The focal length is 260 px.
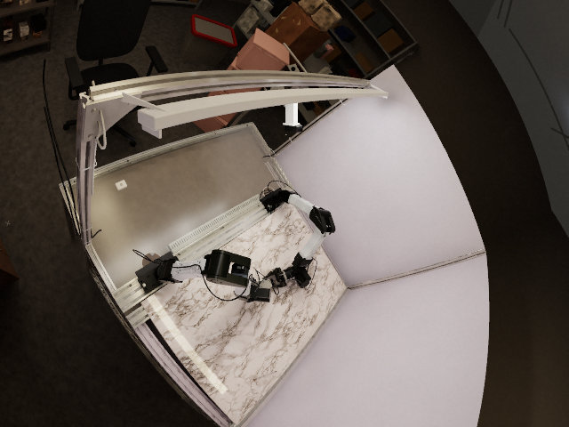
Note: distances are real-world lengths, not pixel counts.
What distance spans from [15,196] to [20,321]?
0.81m

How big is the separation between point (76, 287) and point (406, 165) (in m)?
2.06

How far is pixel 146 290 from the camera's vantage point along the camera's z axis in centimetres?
90.4

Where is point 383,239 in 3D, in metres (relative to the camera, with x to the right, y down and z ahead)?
(0.588, 0.155, 1.472)

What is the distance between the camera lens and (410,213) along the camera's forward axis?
1.31 m

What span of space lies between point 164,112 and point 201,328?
966 millimetres

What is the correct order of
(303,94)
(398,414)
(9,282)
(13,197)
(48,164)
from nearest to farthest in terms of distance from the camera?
(303,94), (398,414), (9,282), (13,197), (48,164)

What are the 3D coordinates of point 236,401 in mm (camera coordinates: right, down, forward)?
(-218, 847, 955)

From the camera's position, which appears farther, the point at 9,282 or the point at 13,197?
the point at 13,197

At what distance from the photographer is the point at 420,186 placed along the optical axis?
121.8 centimetres

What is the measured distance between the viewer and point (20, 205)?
3.598 ft

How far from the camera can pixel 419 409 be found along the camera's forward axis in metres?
0.60

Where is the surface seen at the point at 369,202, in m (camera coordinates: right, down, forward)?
(0.482, -0.063, 1.434)

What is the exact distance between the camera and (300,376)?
1134 mm

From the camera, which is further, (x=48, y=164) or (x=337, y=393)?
(x=48, y=164)

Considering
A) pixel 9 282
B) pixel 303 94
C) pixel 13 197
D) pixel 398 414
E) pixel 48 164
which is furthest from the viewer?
pixel 48 164

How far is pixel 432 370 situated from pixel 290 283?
2.852 ft

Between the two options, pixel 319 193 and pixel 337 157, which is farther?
pixel 319 193

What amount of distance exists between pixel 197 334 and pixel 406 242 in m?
1.19

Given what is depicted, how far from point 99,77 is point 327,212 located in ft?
5.59

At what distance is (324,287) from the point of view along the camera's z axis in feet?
5.15

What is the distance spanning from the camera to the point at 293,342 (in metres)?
1.28

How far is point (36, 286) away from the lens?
1.05 m
